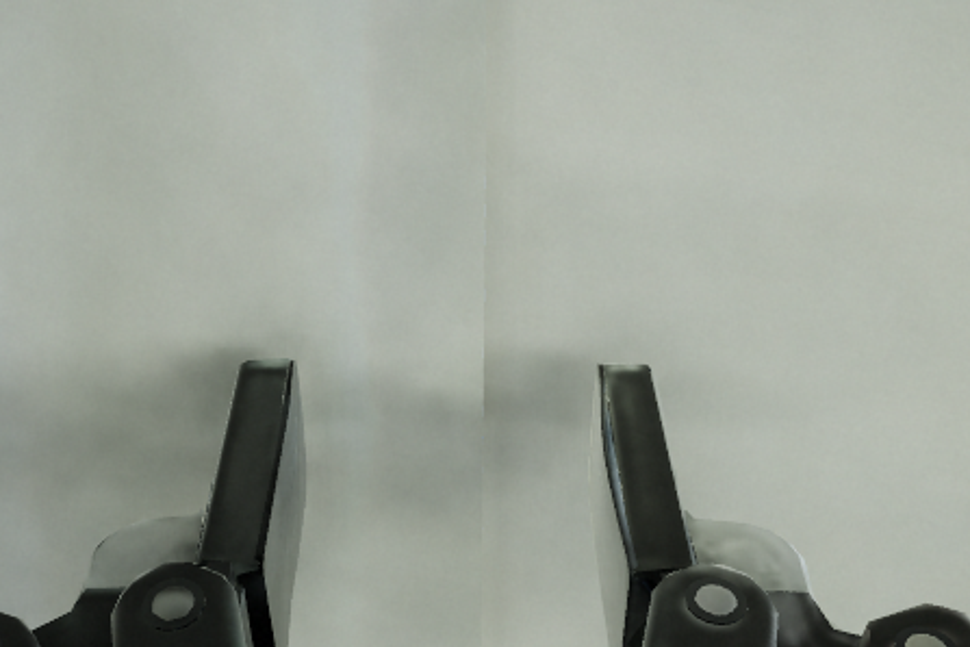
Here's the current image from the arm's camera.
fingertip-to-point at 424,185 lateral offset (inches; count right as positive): -0.1
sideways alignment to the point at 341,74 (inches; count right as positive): -0.5
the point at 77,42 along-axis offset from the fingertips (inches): 0.4
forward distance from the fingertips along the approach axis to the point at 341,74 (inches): 0.4
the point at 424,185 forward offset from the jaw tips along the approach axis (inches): 0.3
